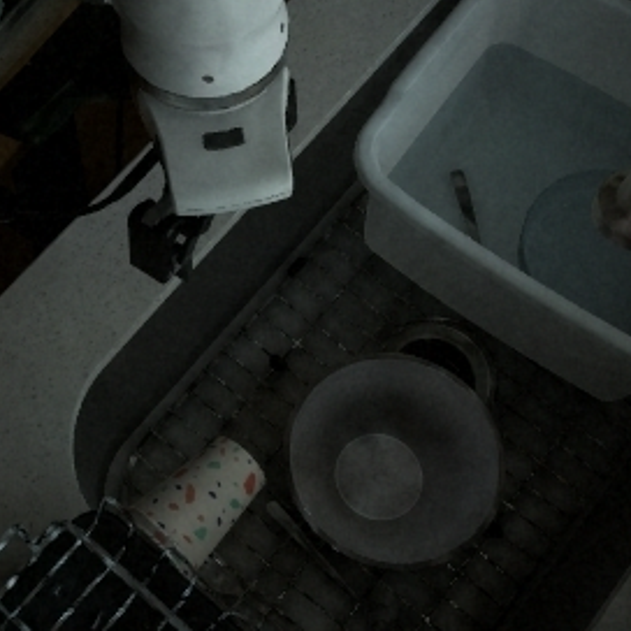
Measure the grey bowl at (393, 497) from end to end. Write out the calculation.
Physical size ≈ 19.6 cm
Edges: (283, 461), (505, 461)
Size in the image = 505 - 283 = 222 px
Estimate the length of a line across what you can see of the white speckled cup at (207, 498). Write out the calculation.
Physical size ≈ 6.8 cm
Edges: (175, 471), (234, 521)
Size in the image = √((234 - 175)² + (521 - 471)²) = 77 px
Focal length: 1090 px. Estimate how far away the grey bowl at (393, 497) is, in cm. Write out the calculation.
Depth = focal length · physical size / size in the image = 1090 · 19.6 / 222 = 96.2 cm
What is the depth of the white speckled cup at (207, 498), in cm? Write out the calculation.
Depth = focal length · physical size / size in the image = 1090 · 6.8 / 77 = 96.3 cm
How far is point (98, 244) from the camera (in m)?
0.894
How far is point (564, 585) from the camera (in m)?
0.940
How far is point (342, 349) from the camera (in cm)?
111.5
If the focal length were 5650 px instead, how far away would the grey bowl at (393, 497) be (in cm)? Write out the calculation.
Depth = focal length · physical size / size in the image = 5650 · 19.6 / 222 = 498.8 cm
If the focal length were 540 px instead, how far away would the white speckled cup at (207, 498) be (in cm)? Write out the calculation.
Depth = focal length · physical size / size in the image = 540 · 6.8 / 77 = 47.7 cm
